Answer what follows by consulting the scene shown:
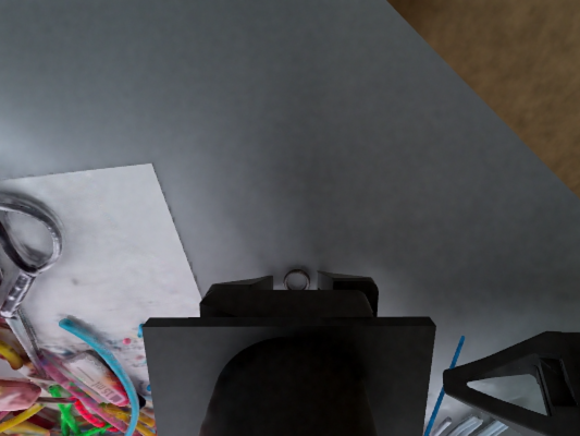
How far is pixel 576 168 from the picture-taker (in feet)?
3.342

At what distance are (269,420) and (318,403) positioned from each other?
0.014m

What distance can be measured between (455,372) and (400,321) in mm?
152

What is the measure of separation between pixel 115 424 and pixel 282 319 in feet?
0.921

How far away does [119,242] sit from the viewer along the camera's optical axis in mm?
184

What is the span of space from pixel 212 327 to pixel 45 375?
24.2cm

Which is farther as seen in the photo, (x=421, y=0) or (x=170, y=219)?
(x=421, y=0)

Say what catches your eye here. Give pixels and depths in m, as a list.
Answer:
- large scissors (22, 288): 0.187 m
- small tube (94, 368): 0.245 m
- pink pipe cleaner (48, 367): 0.243 m
- curved light blue pipe cleaner (69, 323): 0.217 m

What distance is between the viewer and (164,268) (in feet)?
0.650

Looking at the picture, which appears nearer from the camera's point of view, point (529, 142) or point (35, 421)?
point (35, 421)

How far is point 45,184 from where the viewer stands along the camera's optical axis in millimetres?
161

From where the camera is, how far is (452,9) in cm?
73.9

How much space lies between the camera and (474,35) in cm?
77.3

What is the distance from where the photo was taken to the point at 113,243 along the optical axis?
18.5 centimetres

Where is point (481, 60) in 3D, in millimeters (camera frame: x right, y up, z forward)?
(534, 436, 808)

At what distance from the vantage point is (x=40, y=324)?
223 millimetres

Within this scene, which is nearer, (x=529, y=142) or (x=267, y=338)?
(x=267, y=338)

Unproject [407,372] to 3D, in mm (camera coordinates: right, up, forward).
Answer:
(43, -56, 106)
